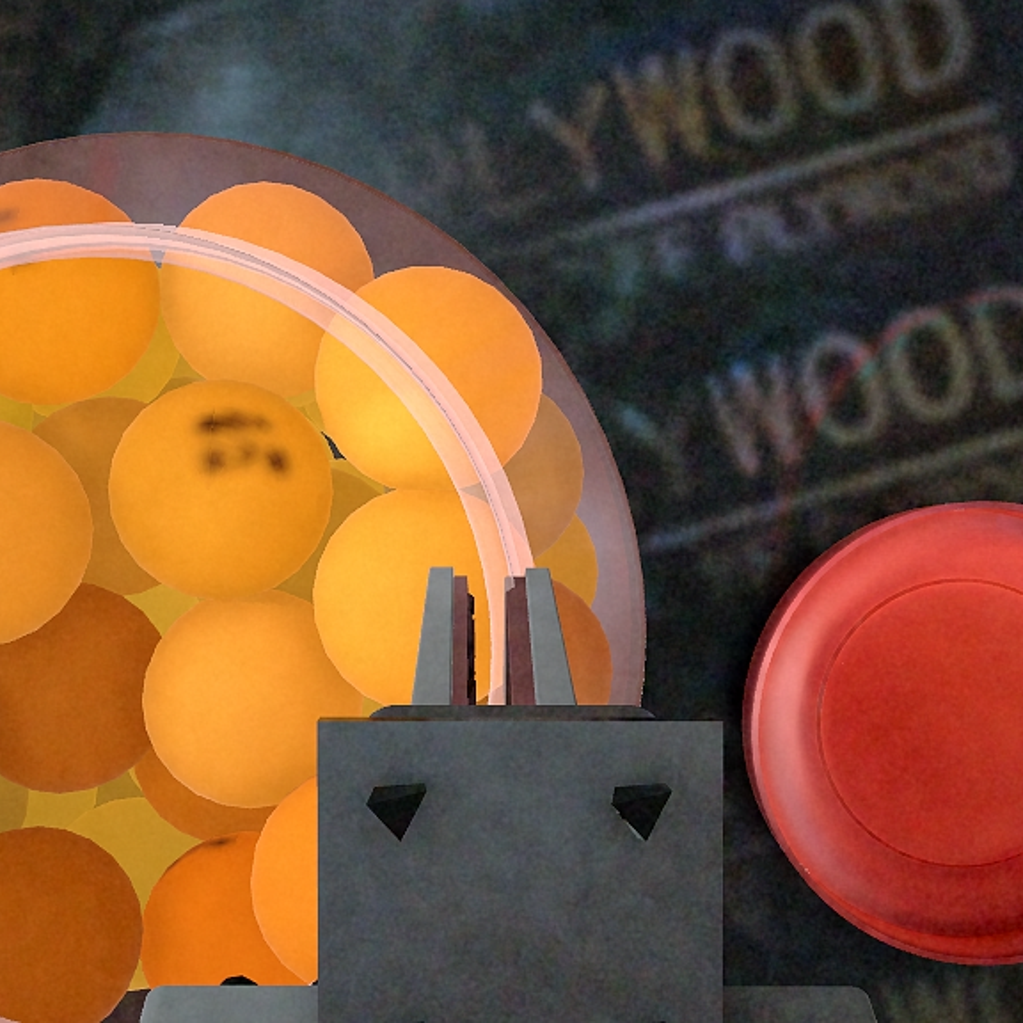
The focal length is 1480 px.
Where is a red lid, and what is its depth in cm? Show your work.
Location: (887, 780)
Edge pixels: (943, 504), (943, 960)
Apparent size = 960 - 504 = 456 px
Physical size ≈ 12.7 cm
Depth = focal length * physical size / apparent size = 1480 * 12.7 / 456 = 41.2 cm
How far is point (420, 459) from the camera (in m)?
0.248
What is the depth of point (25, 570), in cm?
24.5
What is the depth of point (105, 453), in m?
0.278
